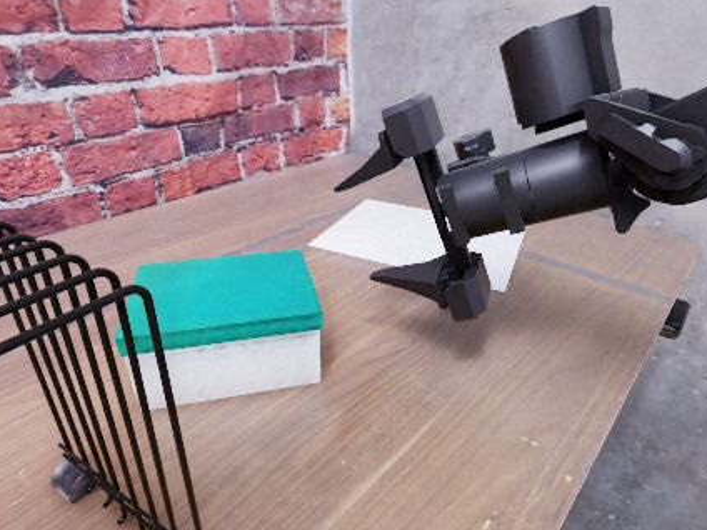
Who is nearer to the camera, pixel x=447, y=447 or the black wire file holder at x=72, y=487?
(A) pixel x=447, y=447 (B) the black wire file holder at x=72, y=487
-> (B) the black wire file holder at x=72, y=487
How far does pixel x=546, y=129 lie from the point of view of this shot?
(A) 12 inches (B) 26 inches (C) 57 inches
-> (A) 12 inches
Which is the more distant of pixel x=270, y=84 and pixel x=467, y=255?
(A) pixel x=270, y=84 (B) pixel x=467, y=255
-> (A) pixel x=270, y=84
